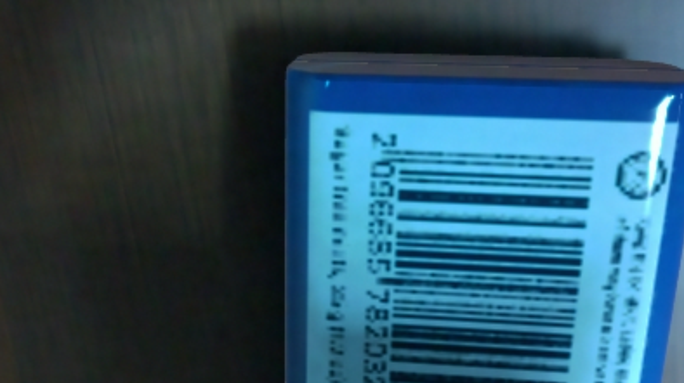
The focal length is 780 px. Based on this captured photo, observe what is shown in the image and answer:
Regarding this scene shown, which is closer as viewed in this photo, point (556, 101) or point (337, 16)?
point (556, 101)

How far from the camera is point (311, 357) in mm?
80

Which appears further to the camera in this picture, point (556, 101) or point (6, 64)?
point (6, 64)

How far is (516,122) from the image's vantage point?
0.071m

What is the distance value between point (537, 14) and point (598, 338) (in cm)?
3.7

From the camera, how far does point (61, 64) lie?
9.4cm

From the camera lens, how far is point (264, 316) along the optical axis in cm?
10.2

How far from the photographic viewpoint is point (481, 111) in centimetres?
7.1

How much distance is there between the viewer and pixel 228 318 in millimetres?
103

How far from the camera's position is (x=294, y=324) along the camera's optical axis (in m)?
0.080

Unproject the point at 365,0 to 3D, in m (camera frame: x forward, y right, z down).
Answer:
(0.090, 0.003, -0.022)

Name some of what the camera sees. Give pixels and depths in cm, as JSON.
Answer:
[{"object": "mint box", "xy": [495, 326], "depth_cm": 7.7}]

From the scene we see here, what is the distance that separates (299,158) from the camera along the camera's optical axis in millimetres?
75

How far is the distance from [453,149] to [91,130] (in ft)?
0.160

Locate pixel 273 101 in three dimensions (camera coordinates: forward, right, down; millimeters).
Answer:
(94, -8, -11)

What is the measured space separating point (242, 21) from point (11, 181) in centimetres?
3.7
